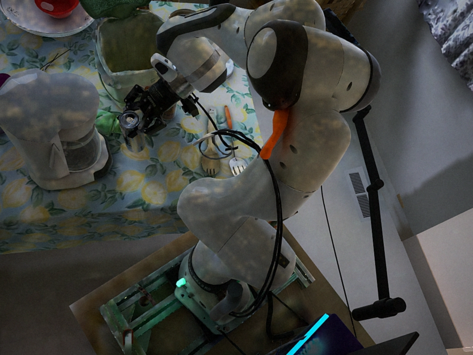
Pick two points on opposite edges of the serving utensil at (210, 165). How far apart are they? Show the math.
Actual size ≈ 6.3 cm
Opposite edges: (201, 163), (219, 168)
Size in pixels = √((219 - 201)² + (168 - 163)²) = 19 px
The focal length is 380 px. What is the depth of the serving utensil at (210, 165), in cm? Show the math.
Depth = focal length × actual size / size in pixels = 380 × 6.3 / 19 = 126.0 cm
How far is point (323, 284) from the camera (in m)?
1.132
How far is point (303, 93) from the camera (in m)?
0.520
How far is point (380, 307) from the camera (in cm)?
94.3
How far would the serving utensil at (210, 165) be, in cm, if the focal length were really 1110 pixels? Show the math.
Depth = focal length × actual size / size in pixels = 1110 × 6.3 / 19 = 368.1 cm
